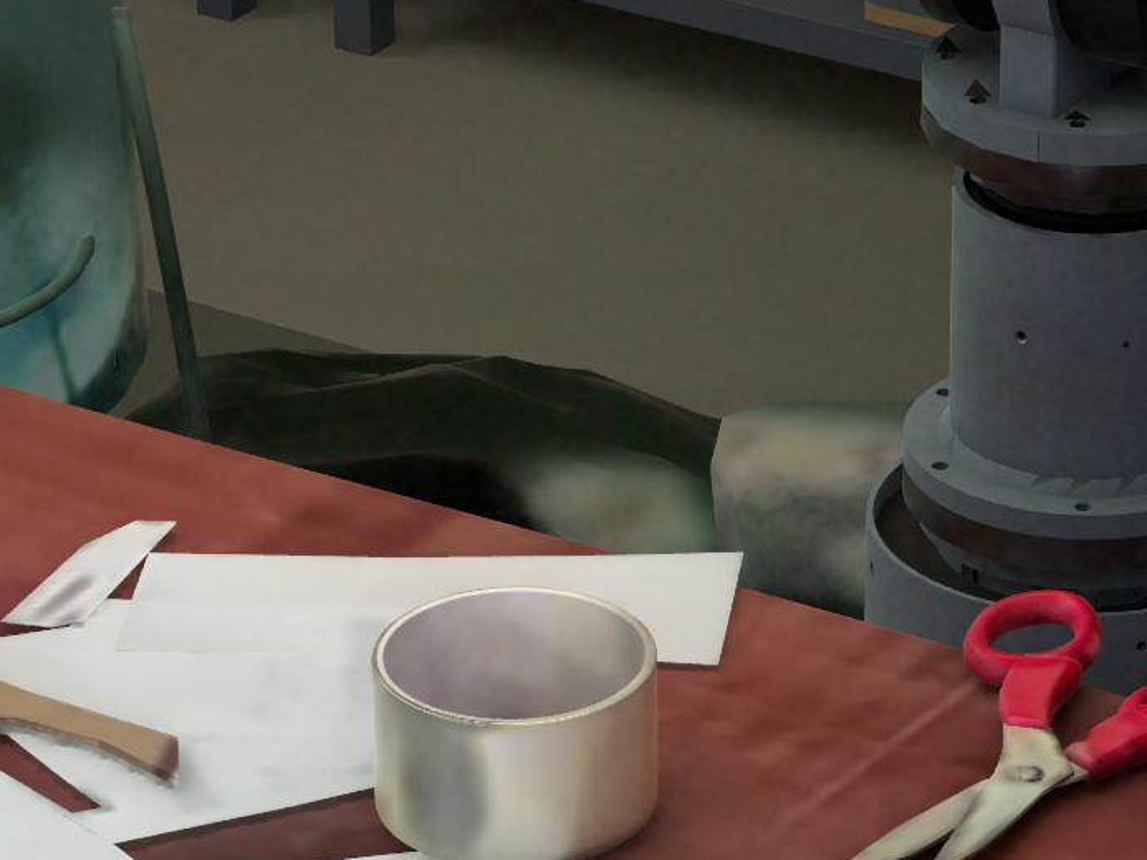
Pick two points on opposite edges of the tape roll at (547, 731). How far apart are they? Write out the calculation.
Physical size ~ 8.5 cm
Edges: (374, 727), (657, 727)
Size in pixels = 657 - 374 = 283 px
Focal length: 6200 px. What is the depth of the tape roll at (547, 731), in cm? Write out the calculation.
Distance from the camera = focal length * physical size / size in pixels = 6200 * 8.5 / 283 = 186.2 cm
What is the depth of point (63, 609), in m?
2.011
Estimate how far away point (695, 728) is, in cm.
193.7
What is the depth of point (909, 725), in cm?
193.4
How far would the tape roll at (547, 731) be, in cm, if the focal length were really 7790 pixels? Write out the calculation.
Distance from the camera = focal length * physical size / size in pixels = 7790 * 8.5 / 283 = 234.0 cm
